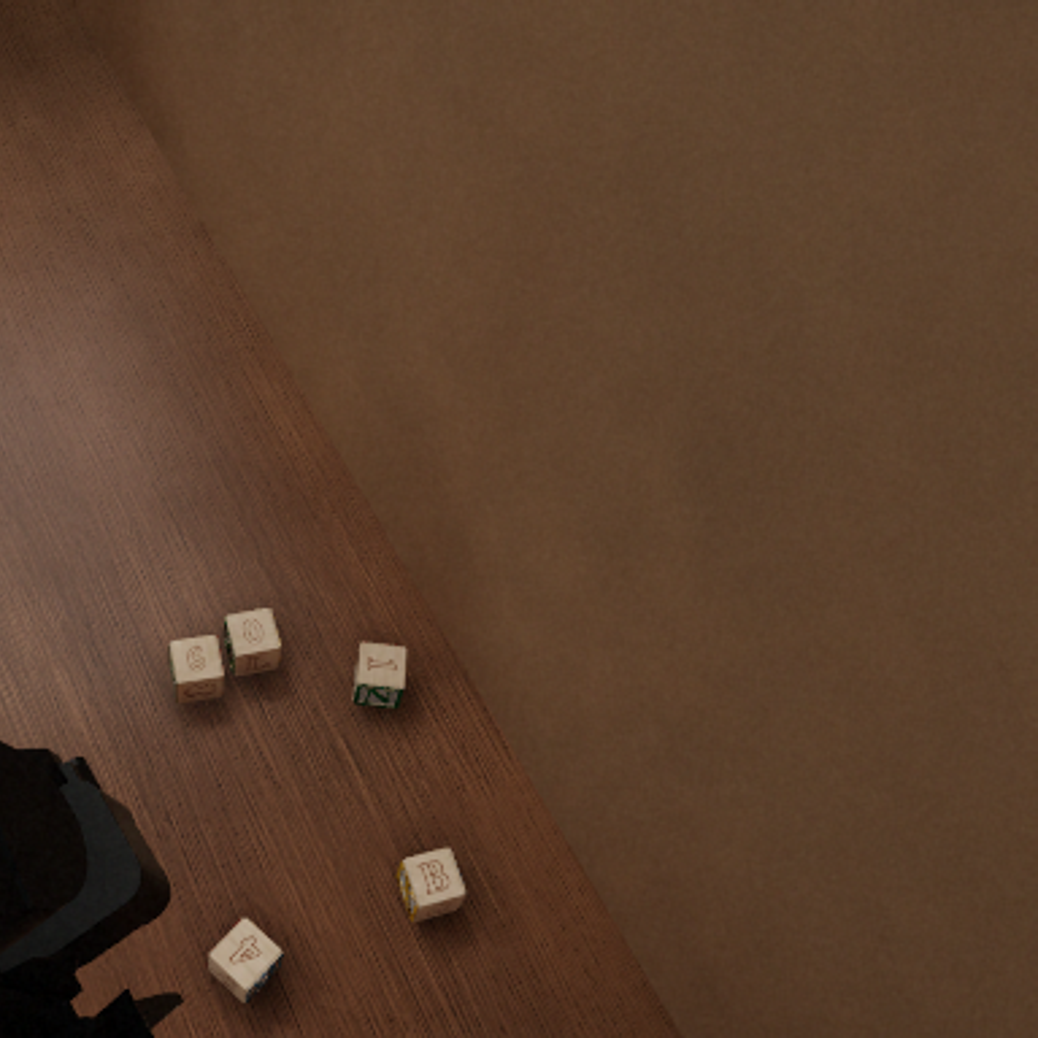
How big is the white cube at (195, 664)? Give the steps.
Physical size: about 3.9 cm
Edge pixels: (192, 638), (201, 699)
Size in the image = sqrt((201 - 192)^2 + (699 - 638)^2) = 62 px
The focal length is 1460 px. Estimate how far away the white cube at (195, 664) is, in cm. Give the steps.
Distance = focal length * physical size / size in the image = 1460 * 3.9 / 62 = 91.8 cm
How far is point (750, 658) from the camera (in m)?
0.629
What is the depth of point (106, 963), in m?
0.822
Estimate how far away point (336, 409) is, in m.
0.997
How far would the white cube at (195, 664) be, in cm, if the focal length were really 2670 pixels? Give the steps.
Distance = focal length * physical size / size in the image = 2670 * 3.9 / 62 = 168.0 cm
